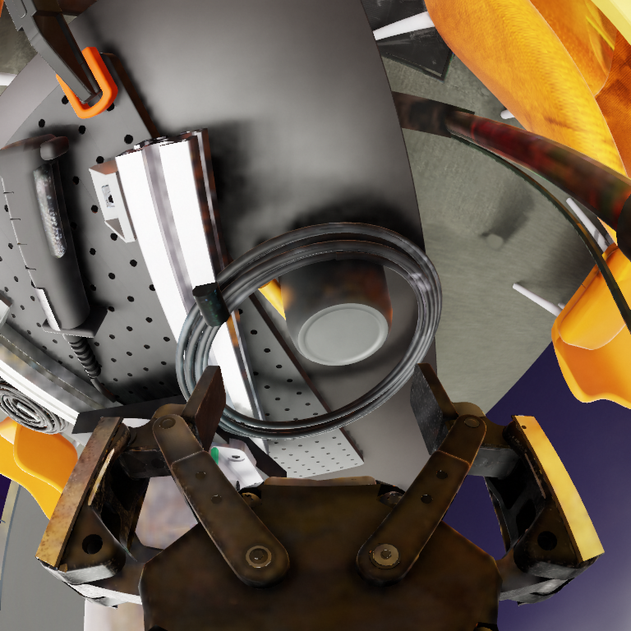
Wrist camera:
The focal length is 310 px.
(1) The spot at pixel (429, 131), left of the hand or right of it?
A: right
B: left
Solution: A
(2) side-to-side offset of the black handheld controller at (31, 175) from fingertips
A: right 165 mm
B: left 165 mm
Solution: B
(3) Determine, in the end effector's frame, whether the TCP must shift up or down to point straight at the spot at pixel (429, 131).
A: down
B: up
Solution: B
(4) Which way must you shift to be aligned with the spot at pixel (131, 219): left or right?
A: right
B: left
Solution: B
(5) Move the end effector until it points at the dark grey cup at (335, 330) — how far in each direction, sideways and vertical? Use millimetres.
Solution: Right 10 mm / up 1 mm.
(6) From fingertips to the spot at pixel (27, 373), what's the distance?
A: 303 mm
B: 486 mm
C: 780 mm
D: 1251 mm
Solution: A
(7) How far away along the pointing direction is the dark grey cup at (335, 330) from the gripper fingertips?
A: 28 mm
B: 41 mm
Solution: B
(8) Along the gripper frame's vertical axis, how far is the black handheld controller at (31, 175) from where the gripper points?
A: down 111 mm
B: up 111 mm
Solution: B
